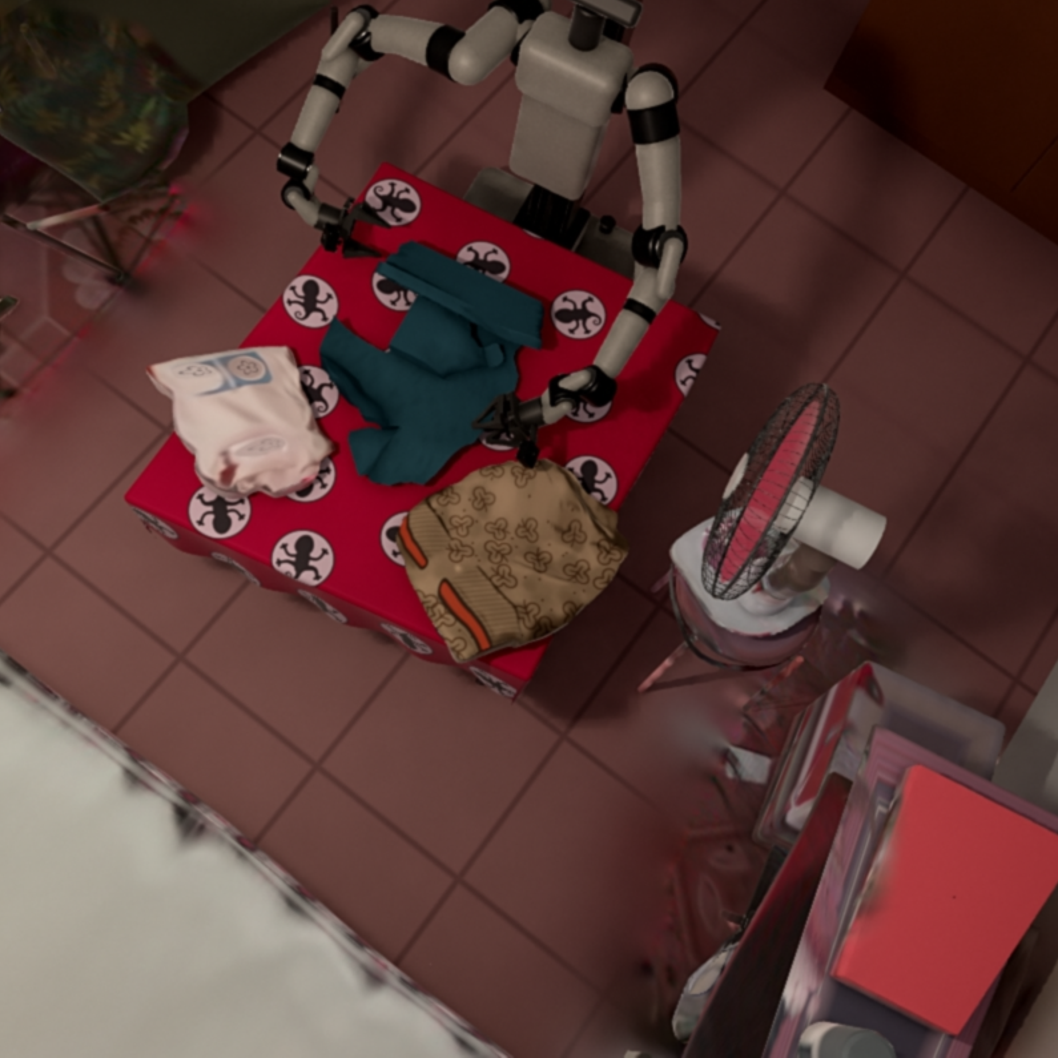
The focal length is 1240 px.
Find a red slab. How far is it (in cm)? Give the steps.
Location: (886, 945)
Opposite edges: (890, 1007), (994, 802)
Size in pixels = sqrt((994 - 890)^2 + (1007 - 802)^2) = 230 px
Actual size ≈ 38.2 cm
Distance = focal length * actual size / size in pixels = 1240 * 38.2 / 230 = 205.9 cm
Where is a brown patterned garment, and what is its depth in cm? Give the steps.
Location: (522, 555)
Opposite edges: (473, 472), (557, 630)
Size in pixels = sqrt((557 - 473)^2 + (630 - 472)^2) = 179 px
Actual size ≈ 35.5 cm
Distance = focal length * actual size / size in pixels = 1240 * 35.5 / 179 = 245.9 cm
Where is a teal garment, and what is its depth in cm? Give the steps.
Location: (481, 318)
Opposite edges: (350, 450), (483, 274)
Size in pixels = sqrt((483 - 350)^2 + (450 - 274)^2) = 221 px
Actual size ≈ 46.6 cm
Distance = focal length * actual size / size in pixels = 1240 * 46.6 / 221 = 261.5 cm
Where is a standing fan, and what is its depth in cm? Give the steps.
Location: (763, 588)
Opposite edges: (733, 475), (854, 568)
Size in pixels = sqrt((854 - 733)^2 + (568 - 475)^2) = 153 px
Actual size ≈ 27.3 cm
Distance = focal length * actual size / size in pixels = 1240 * 27.3 / 153 = 221.3 cm
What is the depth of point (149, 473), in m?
2.395
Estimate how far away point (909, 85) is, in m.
3.352
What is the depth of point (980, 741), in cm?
245.5
